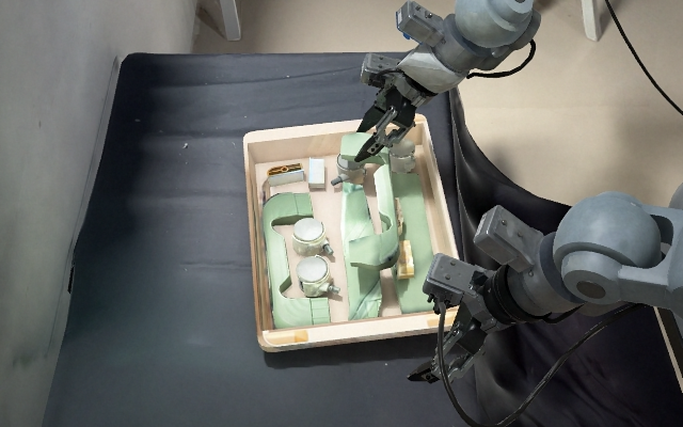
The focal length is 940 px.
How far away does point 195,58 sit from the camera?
166.5 cm

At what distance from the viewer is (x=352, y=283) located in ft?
4.229

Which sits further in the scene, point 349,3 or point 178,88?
point 349,3

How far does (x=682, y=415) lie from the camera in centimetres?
143.0

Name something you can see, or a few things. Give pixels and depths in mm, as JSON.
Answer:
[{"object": "white stand", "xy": [229, 9], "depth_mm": 2274}, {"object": "white caster wheel", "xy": [305, 228], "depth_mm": 1338}, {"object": "white block", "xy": [319, 174], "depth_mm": 1437}, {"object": "green handle", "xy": [376, 253], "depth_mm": 1233}]

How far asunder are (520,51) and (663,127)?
0.397 metres

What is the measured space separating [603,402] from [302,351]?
1.566 ft

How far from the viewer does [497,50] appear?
48.68 inches

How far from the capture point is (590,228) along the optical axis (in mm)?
832

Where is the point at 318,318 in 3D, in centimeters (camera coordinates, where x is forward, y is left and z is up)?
(125.6, 3.1, -14.1)

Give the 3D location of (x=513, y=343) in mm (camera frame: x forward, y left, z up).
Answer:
(1462, -269, -202)

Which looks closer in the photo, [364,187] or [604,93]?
[364,187]

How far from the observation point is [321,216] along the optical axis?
55.16 inches

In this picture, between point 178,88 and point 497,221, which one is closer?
point 497,221

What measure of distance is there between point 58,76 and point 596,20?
148.5 cm

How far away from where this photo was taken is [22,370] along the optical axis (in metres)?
1.178

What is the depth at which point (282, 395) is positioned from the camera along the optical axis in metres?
1.209

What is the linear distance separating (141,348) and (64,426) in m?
0.142
